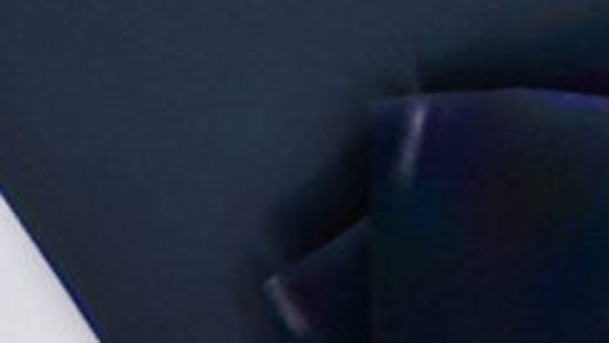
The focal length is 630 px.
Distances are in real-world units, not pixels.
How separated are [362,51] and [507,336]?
66 millimetres

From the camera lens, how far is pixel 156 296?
14.7 centimetres

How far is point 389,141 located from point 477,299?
0.04m

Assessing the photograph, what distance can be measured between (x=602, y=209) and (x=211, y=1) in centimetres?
8.5

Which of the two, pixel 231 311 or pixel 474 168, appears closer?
pixel 474 168

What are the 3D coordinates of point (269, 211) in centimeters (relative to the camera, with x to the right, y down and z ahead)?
(-0.7, 0.9, 13.6)

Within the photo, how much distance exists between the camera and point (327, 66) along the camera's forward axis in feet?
0.41

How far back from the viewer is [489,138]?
0.11 m

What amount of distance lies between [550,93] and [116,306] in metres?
0.10

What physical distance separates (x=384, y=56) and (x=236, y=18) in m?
0.03

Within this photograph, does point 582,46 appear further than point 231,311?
No

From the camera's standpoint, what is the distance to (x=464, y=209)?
0.386 feet

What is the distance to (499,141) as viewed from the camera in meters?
0.11

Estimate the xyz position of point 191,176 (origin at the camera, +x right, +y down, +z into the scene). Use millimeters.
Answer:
(-23, 1, 135)

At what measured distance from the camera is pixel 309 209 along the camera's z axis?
0.14 meters

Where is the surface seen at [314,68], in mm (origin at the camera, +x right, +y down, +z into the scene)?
(2, -20, 124)

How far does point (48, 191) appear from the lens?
140 millimetres

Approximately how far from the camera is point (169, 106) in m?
0.13

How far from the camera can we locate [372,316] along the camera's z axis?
0.13 metres
